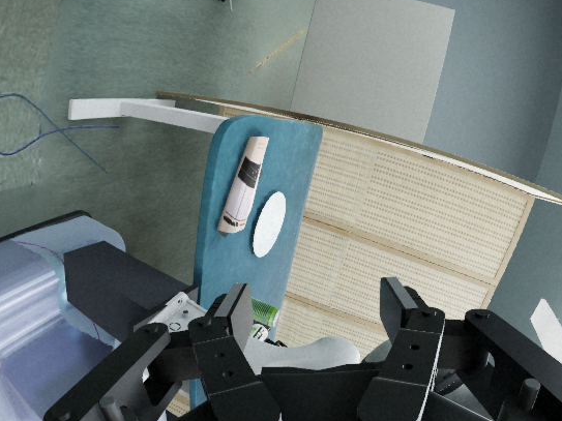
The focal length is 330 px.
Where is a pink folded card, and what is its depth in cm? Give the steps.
Pixel: (253, 170)
Endpoints: (229, 232), (262, 136)
Apparent span = √((262 − 229)² + (232 − 136)²) = 102 px
Real span ≈ 22.2 cm
Depth = focal length × real span / apparent span = 330 × 22.2 / 102 = 71.8 cm
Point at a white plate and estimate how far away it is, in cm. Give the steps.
Pixel: (271, 219)
Endpoints: (258, 256), (280, 192)
Apparent span = √((280 − 258)² + (256 − 192)²) = 68 px
Real span ≈ 20.1 cm
Depth = focal length × real span / apparent span = 330 × 20.1 / 68 = 97.5 cm
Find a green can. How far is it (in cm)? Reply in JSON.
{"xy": [266, 309], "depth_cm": 86.3}
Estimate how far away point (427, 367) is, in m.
0.07
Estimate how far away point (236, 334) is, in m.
0.12
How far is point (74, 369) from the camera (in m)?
0.57
